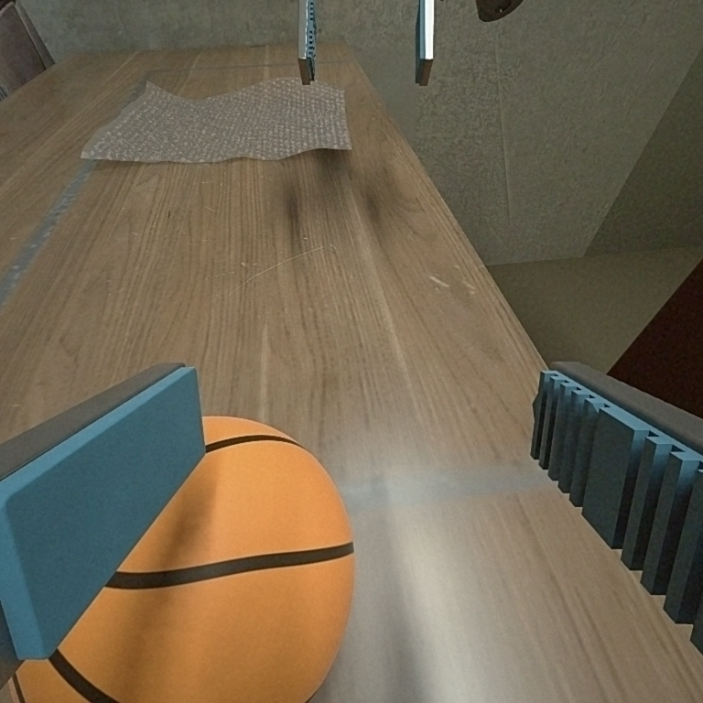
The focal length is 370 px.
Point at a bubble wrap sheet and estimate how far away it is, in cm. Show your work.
Pixel: (222, 125)
Opposite edges: (111, 122), (345, 117)
Size in the image = sqrt((345 - 111)^2 + (122 - 117)^2) = 234 px
Real size ≈ 37.7 cm
Distance = focal length * real size / size in the image = 370 * 37.7 / 234 = 59.6 cm
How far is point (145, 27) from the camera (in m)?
0.991
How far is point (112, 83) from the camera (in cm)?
81.9
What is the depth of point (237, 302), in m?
0.347
